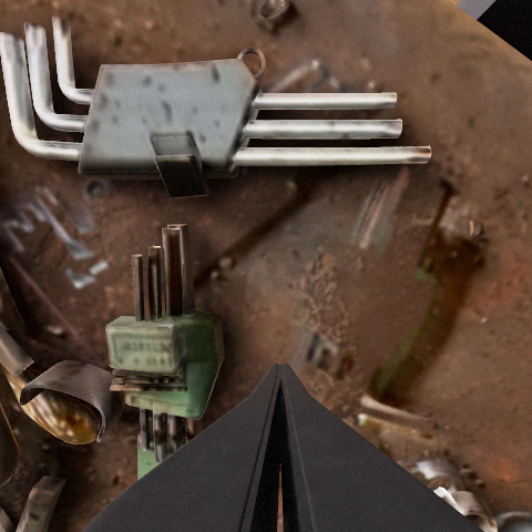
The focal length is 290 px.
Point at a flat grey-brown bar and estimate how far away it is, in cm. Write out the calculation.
Pixel: (41, 502)
Edge pixels: (27, 500), (54, 510)
Size in the image = sqrt((54 - 27)^2 + (510 - 500)^2) = 29 px
Actual size: about 1.6 cm
Depth = focal length * actual size / size in the image = 290 * 1.6 / 29 = 16.0 cm
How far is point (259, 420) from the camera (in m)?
0.061
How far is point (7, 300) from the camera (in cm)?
14.1
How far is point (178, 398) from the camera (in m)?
0.131
